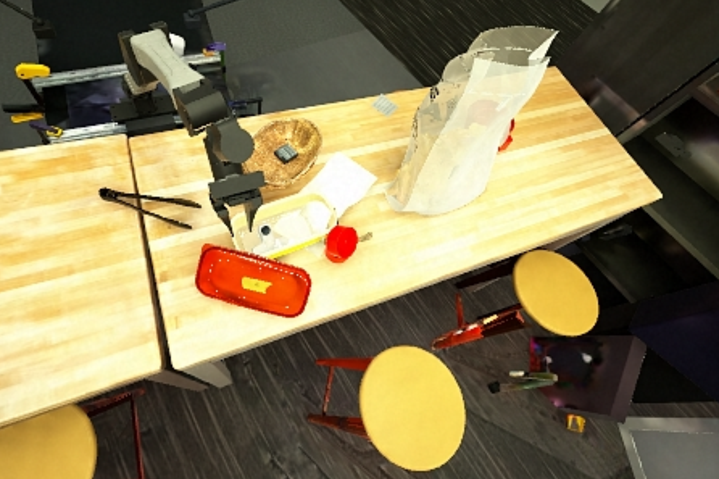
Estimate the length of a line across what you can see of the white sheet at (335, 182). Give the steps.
Actual span: about 13.4 cm
Edges: (320, 169), (356, 202)
Apparent span = sqrt((356 - 320)^2 + (202 - 169)^2) = 49 px
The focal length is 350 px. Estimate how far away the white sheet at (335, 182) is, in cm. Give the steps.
Depth = focal length * actual span / apparent span = 350 * 13.4 / 49 = 95.7 cm
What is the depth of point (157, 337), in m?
0.69
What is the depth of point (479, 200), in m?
0.97
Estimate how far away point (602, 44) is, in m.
1.33
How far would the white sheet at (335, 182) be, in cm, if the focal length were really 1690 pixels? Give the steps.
Depth = focal length * actual span / apparent span = 1690 * 13.4 / 49 = 462.2 cm
